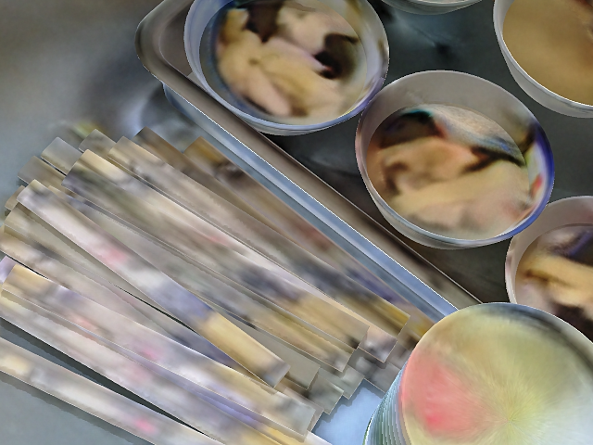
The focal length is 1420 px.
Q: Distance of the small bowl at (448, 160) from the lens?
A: Around 35.0 in.
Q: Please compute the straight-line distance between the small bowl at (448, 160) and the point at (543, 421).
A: It comes to 7.8 in.
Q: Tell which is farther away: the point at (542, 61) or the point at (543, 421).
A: The point at (542, 61) is the more distant one.
